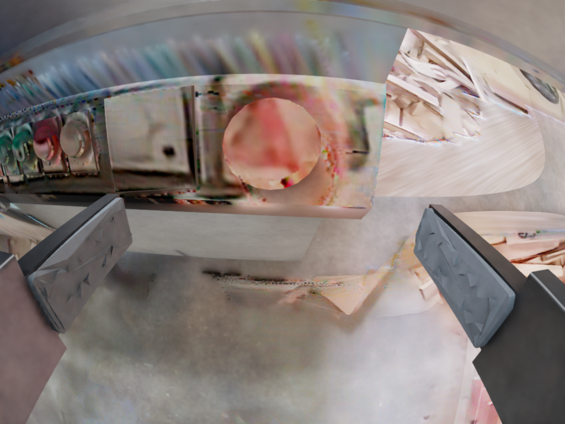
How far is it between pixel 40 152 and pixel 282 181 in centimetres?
19.9

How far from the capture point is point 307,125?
5.22 inches

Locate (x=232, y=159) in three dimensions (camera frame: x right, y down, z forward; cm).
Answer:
(-2.7, -2.8, 14.2)

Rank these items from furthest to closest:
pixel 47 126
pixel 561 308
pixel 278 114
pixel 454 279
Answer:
pixel 47 126 > pixel 278 114 > pixel 454 279 > pixel 561 308

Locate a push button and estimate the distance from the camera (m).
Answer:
(77, 146), 0.152 m

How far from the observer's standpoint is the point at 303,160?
13.9cm

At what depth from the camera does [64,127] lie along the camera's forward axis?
14.7cm

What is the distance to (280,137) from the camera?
0.438ft

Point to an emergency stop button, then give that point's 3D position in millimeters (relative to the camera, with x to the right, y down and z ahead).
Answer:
[276,134], at (-3, -39, 133)

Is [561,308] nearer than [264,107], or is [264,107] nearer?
[561,308]

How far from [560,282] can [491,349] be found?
19 millimetres

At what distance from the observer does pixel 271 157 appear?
0.138 m

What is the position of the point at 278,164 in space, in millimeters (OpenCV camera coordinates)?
(-2, -25, 140)

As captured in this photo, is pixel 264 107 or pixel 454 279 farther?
pixel 264 107

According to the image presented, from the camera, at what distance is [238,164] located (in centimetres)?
14.1

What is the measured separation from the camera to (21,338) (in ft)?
0.093

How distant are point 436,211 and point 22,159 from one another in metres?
0.285

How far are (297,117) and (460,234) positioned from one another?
0.099m

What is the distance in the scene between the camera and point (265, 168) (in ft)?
0.464
